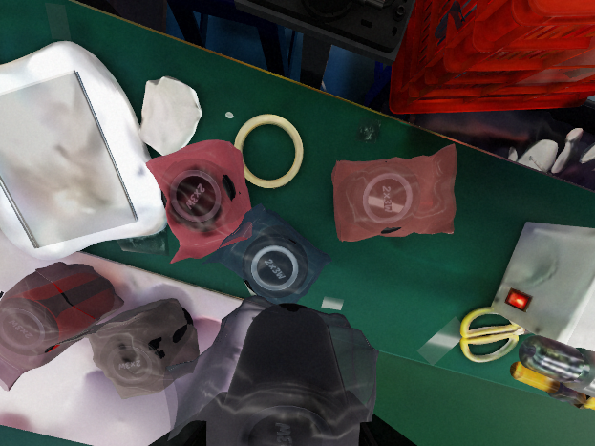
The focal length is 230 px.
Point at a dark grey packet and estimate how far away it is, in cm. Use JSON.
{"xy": [267, 411], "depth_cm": 11.7}
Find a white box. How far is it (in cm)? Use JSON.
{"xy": [584, 336], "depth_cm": 28.3}
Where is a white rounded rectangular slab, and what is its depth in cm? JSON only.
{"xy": [30, 134], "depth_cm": 30.0}
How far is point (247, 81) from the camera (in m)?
0.313
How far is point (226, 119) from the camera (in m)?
0.323
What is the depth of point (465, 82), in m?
0.429
